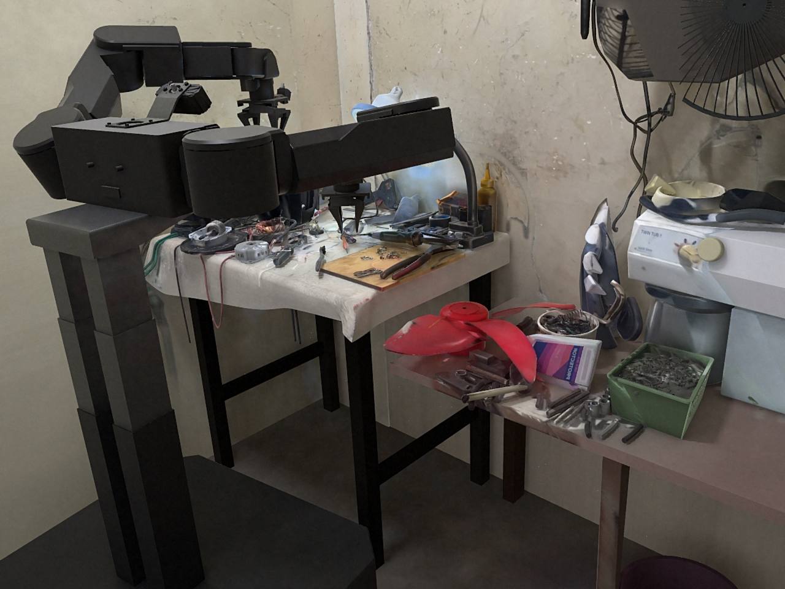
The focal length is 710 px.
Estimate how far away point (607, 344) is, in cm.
138.6
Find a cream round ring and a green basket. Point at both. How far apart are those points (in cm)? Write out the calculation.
Cream round ring: at (706, 203), depth: about 113.5 cm
Green basket: at (643, 411), depth: about 112.7 cm
Offset in the image plane: about 34.9 cm
Depth offset = 113.5 - 112.7 = 0.8 cm
Straight-line distance = sqrt(offset in the image plane^2 + depth offset^2) = sqrt(34.9^2 + 0.8^2) = 34.9 cm
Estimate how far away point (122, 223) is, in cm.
99.5
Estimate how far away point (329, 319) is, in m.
2.140
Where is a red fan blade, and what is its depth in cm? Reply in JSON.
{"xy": [436, 332], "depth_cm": 134.4}
